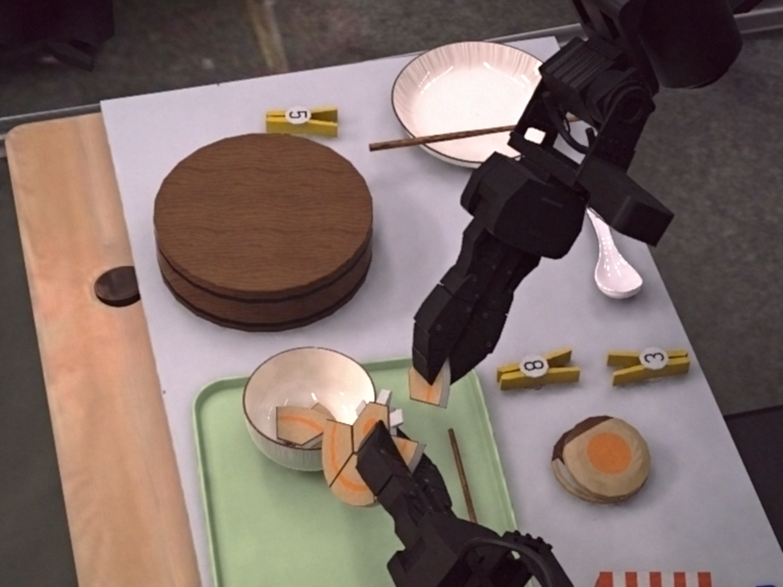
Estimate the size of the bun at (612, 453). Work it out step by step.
Physical size ≈ 8.4 cm
Opposite edges: (564, 488), (640, 435)
Size in pixels = √((640 − 564)² + (488 − 435)²) = 93 px
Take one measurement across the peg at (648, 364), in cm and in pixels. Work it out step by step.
Physical size ≈ 3.2 cm
Opposite edges: (646, 348), (650, 381)
Size in pixels = √((650 − 646)² + (381 − 348)²) = 33 px
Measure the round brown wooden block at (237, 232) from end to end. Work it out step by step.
Physical size ≈ 20.5 cm
Opposite edges: (154, 232), (372, 232)
Size in pixels = 372 − 154 = 218 px
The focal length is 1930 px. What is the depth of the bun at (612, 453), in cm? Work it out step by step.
Distance from the camera = focal length × physical size / size in pixels = 1930 × 8.4 / 93 = 174.3 cm
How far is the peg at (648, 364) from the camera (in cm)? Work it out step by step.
Distance from the camera = focal length × physical size / size in pixels = 1930 × 3.2 / 33 = 187.2 cm
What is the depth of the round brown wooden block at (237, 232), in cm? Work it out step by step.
Distance from the camera = focal length × physical size / size in pixels = 1930 × 20.5 / 218 = 181.5 cm
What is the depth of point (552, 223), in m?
1.486
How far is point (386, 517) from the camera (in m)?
1.671
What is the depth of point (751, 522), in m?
1.680
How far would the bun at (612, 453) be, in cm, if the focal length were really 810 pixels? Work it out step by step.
Distance from the camera = focal length × physical size / size in pixels = 810 × 8.4 / 93 = 73.2 cm
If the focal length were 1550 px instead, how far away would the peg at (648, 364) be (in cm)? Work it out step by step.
Distance from the camera = focal length × physical size / size in pixels = 1550 × 3.2 / 33 = 150.3 cm
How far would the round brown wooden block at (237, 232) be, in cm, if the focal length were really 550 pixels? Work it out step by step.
Distance from the camera = focal length × physical size / size in pixels = 550 × 20.5 / 218 = 51.7 cm
